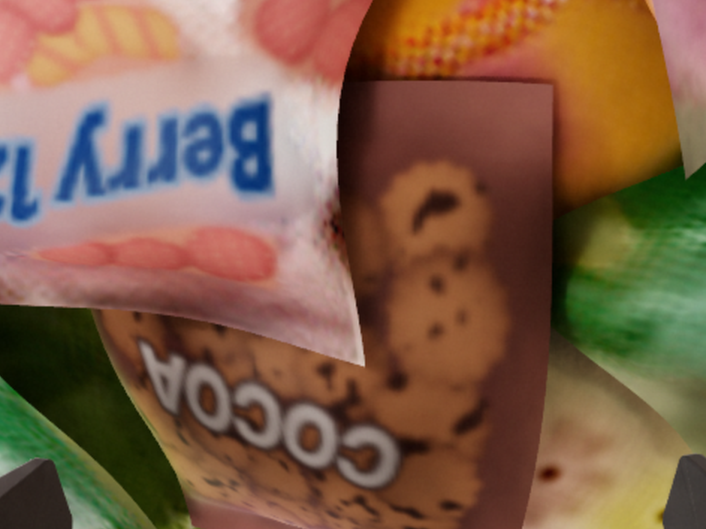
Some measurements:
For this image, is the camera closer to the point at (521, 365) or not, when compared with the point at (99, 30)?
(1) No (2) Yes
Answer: (1) No
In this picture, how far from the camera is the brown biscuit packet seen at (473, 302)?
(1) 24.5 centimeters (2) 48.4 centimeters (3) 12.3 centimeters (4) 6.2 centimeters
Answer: (3) 12.3 centimeters
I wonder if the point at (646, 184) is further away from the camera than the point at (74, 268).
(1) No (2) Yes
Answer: (2) Yes
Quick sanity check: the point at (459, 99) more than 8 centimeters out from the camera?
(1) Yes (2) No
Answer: (1) Yes
